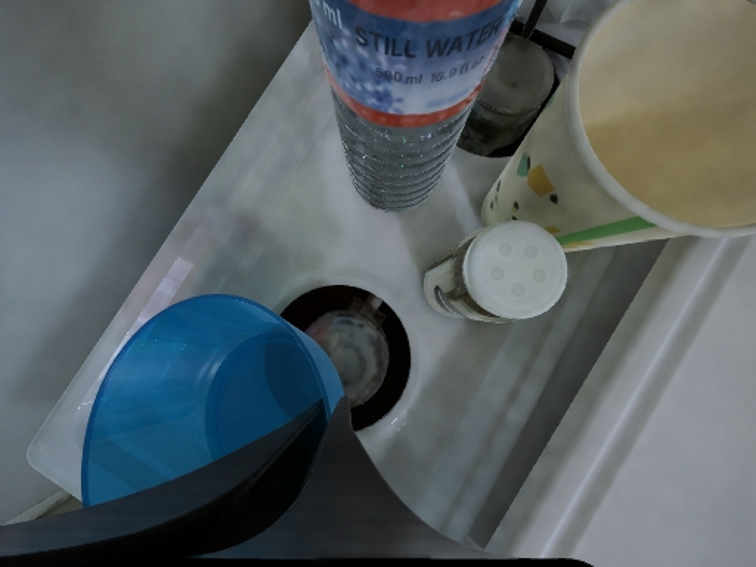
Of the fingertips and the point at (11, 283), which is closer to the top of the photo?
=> the point at (11, 283)
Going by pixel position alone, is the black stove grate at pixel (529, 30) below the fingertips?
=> no
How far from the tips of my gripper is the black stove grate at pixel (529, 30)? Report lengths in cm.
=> ~25.3 centimetres
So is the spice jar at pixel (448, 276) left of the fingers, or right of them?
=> right
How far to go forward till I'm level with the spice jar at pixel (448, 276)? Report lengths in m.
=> ~0.034 metres
